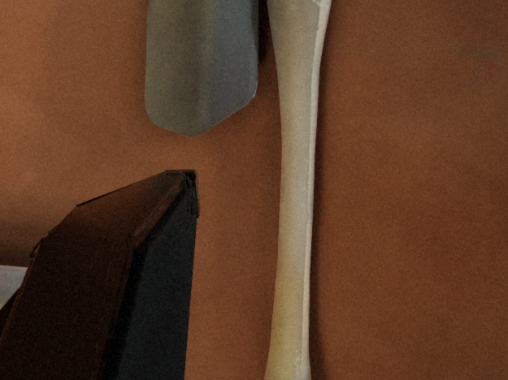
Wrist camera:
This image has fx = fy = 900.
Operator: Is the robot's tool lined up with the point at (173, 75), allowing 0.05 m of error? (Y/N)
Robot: Y
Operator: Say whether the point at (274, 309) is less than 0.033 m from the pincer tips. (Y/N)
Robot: N
